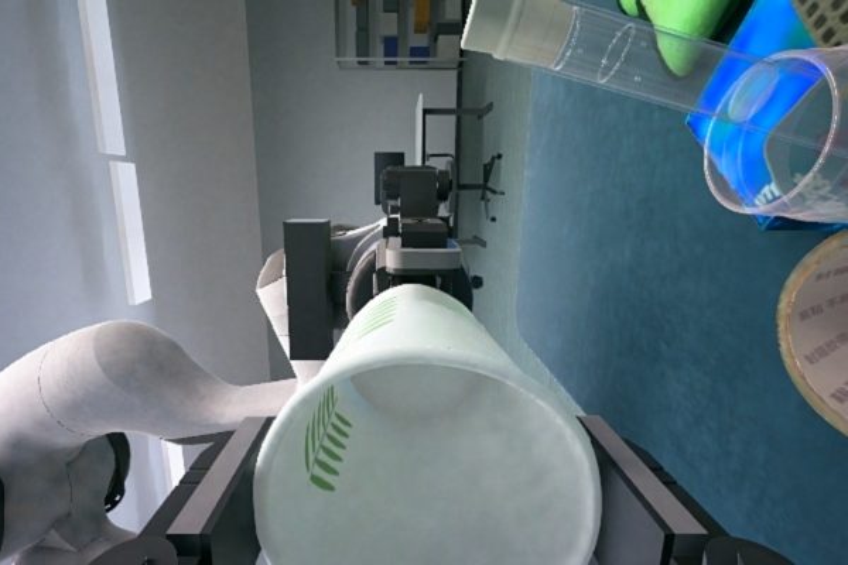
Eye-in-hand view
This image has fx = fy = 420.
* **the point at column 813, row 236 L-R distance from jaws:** Right 23 cm.
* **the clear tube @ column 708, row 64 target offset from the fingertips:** Right 9 cm / up 10 cm / forward 5 cm.
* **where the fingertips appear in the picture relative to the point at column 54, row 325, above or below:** Below.
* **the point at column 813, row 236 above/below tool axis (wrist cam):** Up 4 cm.
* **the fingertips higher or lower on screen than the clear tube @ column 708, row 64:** Lower.
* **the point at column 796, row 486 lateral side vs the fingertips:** Right.
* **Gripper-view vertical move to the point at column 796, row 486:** Down.
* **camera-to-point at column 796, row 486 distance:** 25 cm.
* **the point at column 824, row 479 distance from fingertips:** 27 cm.
